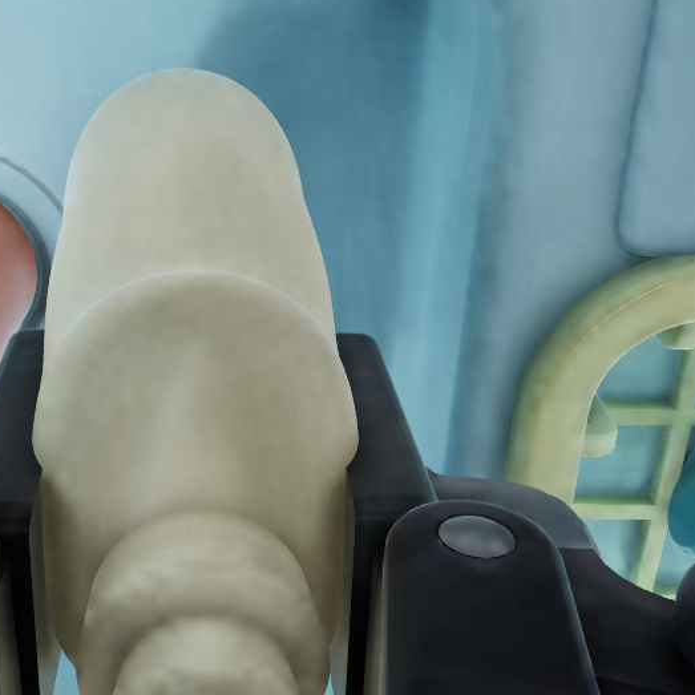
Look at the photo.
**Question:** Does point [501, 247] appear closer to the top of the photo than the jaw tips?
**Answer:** Yes

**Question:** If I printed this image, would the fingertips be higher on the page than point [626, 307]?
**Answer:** No

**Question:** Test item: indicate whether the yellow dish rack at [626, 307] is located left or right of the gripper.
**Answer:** Right

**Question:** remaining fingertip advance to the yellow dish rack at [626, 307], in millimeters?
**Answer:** 50 mm

